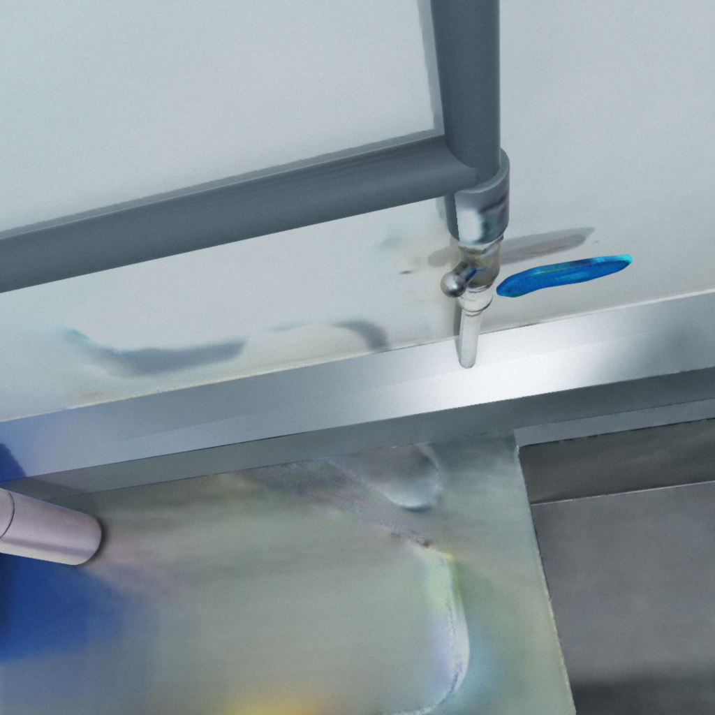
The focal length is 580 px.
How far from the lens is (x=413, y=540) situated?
2.089 feet

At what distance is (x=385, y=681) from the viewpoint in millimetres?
584

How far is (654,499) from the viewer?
3.010 ft

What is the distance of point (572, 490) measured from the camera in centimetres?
88.5

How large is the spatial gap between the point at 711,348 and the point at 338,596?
1.461 ft

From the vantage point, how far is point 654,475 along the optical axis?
0.84 metres

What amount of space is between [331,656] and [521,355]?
1.206ft

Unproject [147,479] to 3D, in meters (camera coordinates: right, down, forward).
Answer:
(-0.258, 0.150, 0.712)

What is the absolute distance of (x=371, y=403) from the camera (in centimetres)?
57.3

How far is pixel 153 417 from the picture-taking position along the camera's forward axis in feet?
1.99

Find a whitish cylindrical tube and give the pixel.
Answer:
(465, 338)

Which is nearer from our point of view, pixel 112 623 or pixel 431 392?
pixel 431 392

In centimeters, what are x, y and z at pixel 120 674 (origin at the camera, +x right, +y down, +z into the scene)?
(-26.3, 35.2, 64.4)

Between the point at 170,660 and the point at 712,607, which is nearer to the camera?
the point at 170,660

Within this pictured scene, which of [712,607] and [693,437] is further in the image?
[712,607]

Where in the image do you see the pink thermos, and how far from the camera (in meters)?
(65, 542), 0.658 meters

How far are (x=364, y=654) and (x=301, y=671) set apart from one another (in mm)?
68

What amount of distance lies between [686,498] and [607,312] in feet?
1.78

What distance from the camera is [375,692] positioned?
582 millimetres
